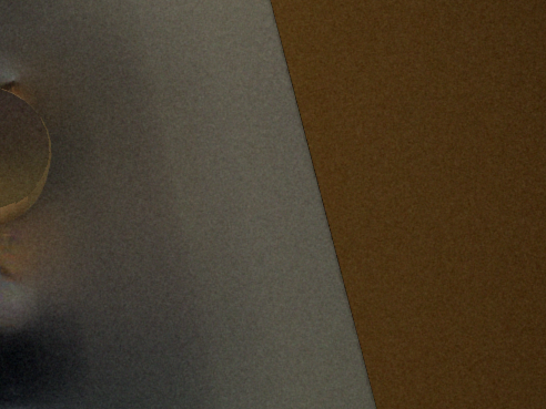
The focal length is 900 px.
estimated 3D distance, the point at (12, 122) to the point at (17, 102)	10 millimeters.
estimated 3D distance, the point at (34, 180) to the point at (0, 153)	18 millimeters.
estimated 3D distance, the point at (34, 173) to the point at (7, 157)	13 millimeters.
